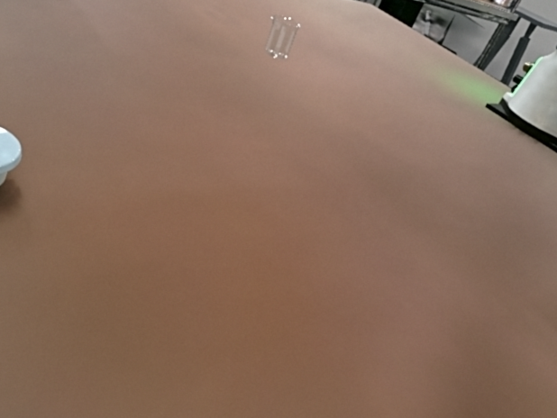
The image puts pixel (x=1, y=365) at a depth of 214 mm.
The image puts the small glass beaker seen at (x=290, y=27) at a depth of 680 mm.
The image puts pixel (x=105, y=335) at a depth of 245 mm.
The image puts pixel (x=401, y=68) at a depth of 908 mm.
